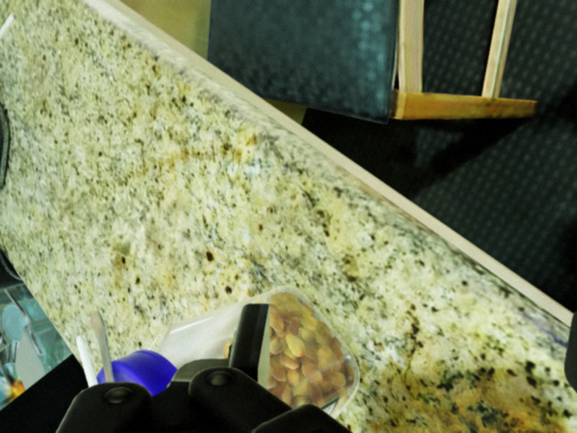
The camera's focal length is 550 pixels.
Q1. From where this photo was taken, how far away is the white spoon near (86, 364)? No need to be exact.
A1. about 16 inches

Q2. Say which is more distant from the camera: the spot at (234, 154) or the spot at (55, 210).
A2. the spot at (55, 210)

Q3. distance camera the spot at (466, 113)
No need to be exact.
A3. about 39 inches

